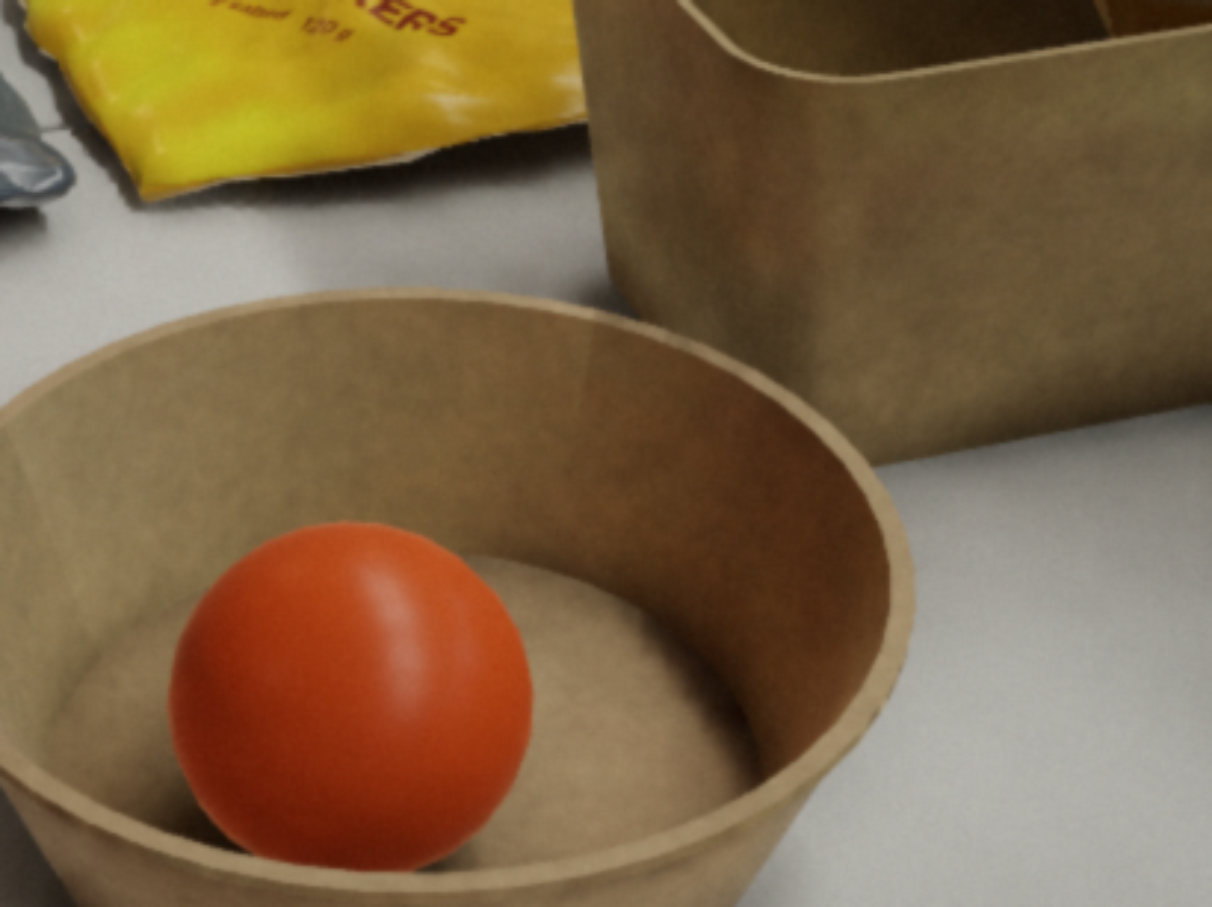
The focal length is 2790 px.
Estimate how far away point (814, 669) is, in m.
0.422
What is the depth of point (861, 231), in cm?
45.7
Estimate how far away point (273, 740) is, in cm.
38.7
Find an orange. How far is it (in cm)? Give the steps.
Pixel: (370, 760)
Opposite edges: (168, 681), (532, 711)
Apparent size = sqrt((532 - 168)^2 + (711 - 681)^2) = 365 px
Actual size: about 5.2 cm
Depth = focal length * actual size / apparent size = 2790 * 5.2 / 365 = 39.7 cm
